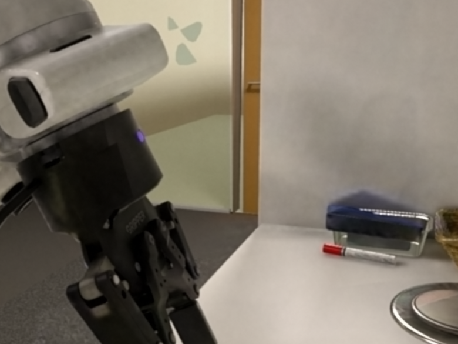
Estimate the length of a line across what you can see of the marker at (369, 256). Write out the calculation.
True size ≈ 12.6 cm
Endpoints: (322, 247), (396, 261)
Size in pixels = √((396 - 322)² + (261 - 247)²) = 75 px
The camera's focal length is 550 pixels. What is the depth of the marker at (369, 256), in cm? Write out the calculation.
Depth = focal length · true size / size in pixels = 550 · 12.6 / 75 = 92.4 cm
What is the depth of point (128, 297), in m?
0.28
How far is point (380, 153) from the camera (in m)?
1.02
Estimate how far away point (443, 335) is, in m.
0.70
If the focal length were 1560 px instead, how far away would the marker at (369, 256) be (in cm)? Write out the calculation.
Depth = focal length · true size / size in pixels = 1560 · 12.6 / 75 = 262.1 cm
